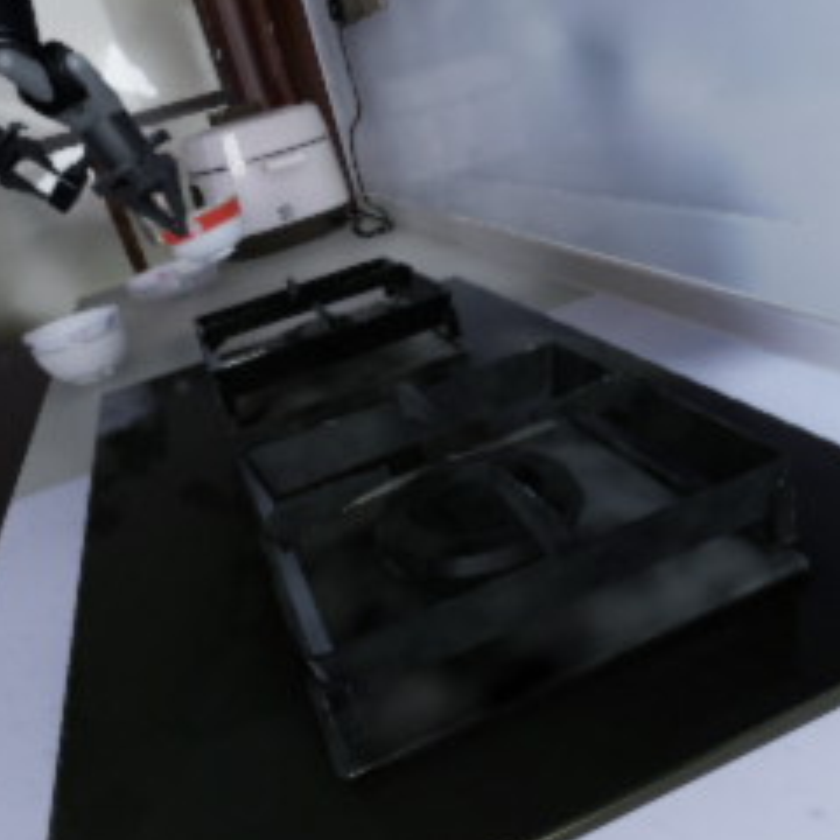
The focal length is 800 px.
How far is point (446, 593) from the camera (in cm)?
38.2
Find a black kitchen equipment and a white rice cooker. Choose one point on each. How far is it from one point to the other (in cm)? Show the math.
Black kitchen equipment: at (740, 484), depth ≈ 32.6 cm
White rice cooker: at (274, 176), depth ≈ 138.2 cm
Offset across the image ≈ 64.7 cm
Depth offset = 138.2 − 32.6 = 105.6 cm
Distance = √(offset across the image² + depth offset²) = √(64.7² + 105.6²) = 123.8 cm
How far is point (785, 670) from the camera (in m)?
0.311
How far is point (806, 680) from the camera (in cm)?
30.4
